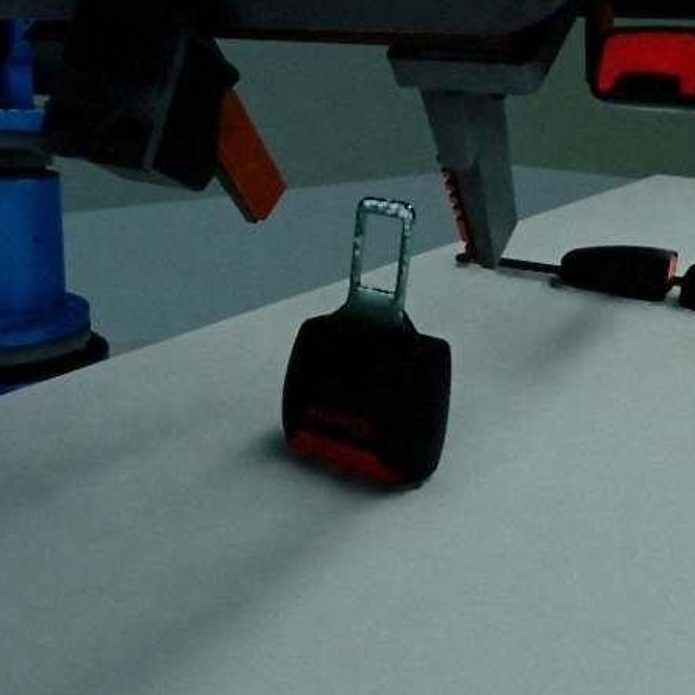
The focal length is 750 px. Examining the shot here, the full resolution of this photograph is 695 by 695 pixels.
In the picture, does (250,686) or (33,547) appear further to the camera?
(33,547)

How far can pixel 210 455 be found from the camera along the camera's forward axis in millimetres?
252

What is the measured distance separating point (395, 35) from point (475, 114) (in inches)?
1.16

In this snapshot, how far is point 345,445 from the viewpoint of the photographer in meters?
0.235

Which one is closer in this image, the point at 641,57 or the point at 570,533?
the point at 570,533

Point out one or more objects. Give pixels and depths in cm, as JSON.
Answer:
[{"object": "black seat belt buckle", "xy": [692, 69], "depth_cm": 30.6}]

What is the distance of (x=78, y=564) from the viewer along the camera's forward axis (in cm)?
19.0

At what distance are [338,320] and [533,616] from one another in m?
0.110

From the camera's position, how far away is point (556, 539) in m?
0.216

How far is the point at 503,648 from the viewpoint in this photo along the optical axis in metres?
0.170

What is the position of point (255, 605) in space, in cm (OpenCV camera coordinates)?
(-2.2, 6.2, 17.9)

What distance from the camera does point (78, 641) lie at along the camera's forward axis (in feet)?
0.537

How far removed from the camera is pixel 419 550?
0.206 metres

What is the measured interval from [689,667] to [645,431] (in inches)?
5.56

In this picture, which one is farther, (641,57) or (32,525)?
(641,57)

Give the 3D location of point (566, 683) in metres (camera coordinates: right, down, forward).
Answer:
(0.048, 0.073, 0.161)

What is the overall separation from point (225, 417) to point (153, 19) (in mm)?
177

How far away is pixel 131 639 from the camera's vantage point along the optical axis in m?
0.165
